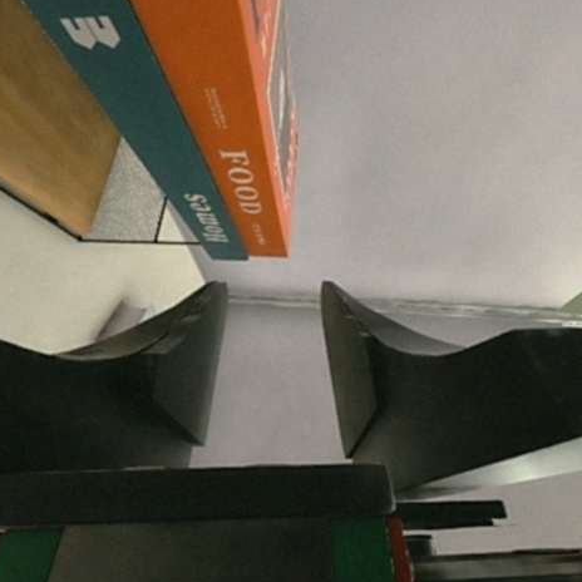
> Identify whichever of the dark teal book at (104, 48) and point (369, 338) lies farther from the camera.
the dark teal book at (104, 48)
> For this image, determine the depth of the orange book at (222, 3).
109 mm
> Find the depth of point (438, 477).
59 mm
> From where this photo was taken, how far away is point (201, 265)?
859 mm
